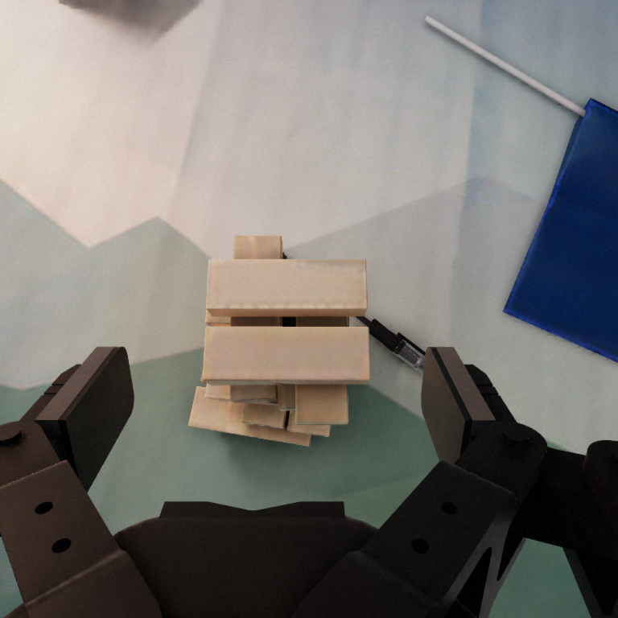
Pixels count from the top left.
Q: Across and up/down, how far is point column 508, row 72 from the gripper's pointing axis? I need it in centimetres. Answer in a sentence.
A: The sideways and vertical offset from the gripper's axis to point column 508, row 72 is 17.3 centimetres to the right and 9.2 centimetres up.
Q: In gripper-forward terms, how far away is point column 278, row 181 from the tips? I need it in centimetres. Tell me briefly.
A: Close to 25.5 centimetres.
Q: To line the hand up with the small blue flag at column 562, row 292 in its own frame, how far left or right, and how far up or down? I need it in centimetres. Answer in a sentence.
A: The gripper should go 19.0 centimetres to the right and 5.4 centimetres down.
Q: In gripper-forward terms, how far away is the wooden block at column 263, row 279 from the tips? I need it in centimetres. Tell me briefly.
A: Close to 8.8 centimetres.
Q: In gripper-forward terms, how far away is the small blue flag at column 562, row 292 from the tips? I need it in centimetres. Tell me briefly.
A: Close to 19.8 centimetres.
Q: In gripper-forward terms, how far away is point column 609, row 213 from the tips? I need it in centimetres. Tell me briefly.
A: Close to 23.5 centimetres.
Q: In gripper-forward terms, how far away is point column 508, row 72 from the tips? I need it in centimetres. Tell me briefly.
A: Close to 31.8 centimetres.
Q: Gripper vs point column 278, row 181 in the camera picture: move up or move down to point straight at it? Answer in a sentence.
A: Shift up, then it points at point column 278, row 181.
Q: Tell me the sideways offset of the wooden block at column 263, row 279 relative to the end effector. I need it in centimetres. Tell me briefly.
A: About 1.2 centimetres to the left, I think.
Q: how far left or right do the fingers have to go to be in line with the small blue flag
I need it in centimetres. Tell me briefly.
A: From here, 19.0 centimetres to the right.
